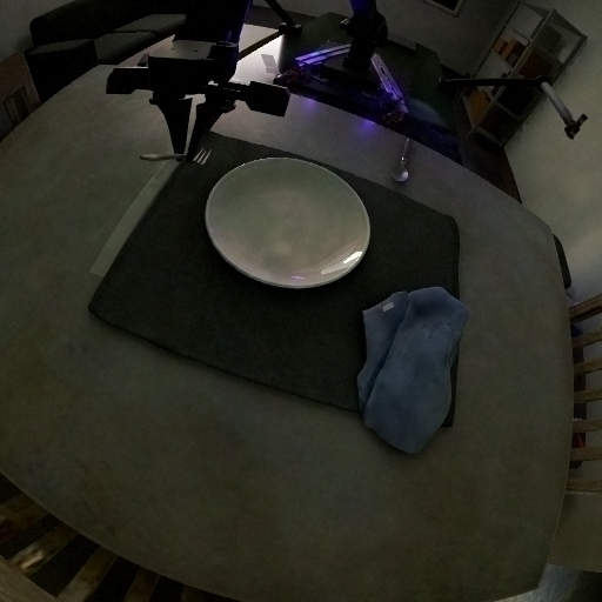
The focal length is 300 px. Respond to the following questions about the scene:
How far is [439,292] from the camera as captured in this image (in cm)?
30.0

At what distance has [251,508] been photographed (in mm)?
232

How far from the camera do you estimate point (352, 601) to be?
20.0cm

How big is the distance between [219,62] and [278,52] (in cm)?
72.6

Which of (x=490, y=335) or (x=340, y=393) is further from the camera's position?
(x=490, y=335)

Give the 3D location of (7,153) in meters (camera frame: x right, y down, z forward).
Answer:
(-0.562, -0.283, 0.330)

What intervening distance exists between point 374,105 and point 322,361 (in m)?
0.599

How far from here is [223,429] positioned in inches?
10.18

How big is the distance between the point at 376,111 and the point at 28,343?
74.5cm

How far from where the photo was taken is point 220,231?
0.320 metres

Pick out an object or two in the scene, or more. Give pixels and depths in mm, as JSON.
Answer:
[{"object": "white plate", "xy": [320, 221], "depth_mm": 364}, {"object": "blue cloth napkin", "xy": [417, 349], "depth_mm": 284}, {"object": "utensil", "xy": [401, 175], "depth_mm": 454}]

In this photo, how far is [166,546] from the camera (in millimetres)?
198

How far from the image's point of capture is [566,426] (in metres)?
0.332

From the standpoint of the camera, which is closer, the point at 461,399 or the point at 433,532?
the point at 433,532

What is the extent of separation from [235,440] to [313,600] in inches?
7.70

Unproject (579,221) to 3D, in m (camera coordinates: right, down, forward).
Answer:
(1.561, -0.446, 1.142)

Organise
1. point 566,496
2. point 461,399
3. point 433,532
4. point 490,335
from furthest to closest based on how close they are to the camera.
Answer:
point 566,496
point 490,335
point 461,399
point 433,532

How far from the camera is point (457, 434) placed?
299mm
